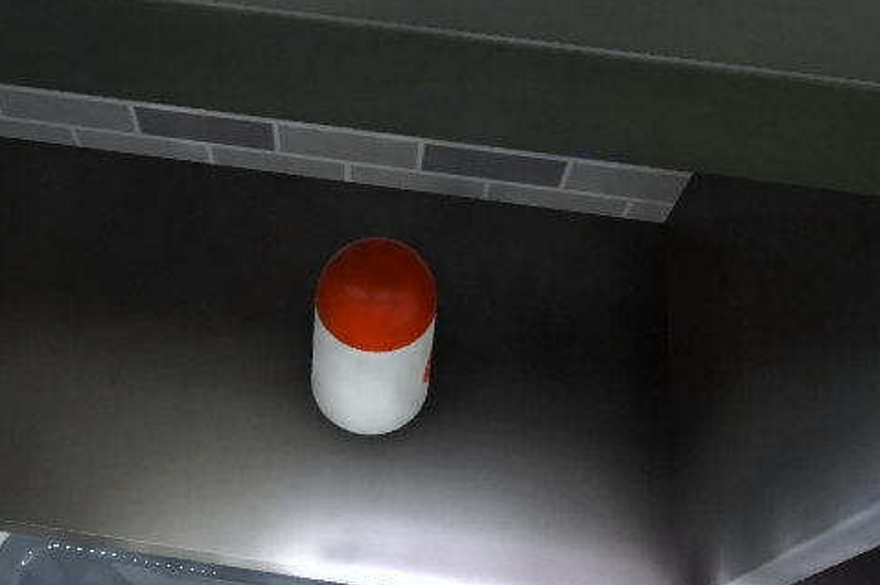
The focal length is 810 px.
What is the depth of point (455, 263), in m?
0.257
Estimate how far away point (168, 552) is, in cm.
21.9
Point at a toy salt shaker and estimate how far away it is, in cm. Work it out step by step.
Pixel: (372, 328)
Endpoints: (314, 332), (432, 338)
Apparent span = sqrt((432 - 314)^2 + (338 - 332)^2) = 118 px
Actual span ≈ 2.9 cm
Distance from the camera = focal length * actual span / apparent span = 810 * 2.9 / 118 = 19.9 cm
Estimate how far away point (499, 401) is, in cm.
23.6
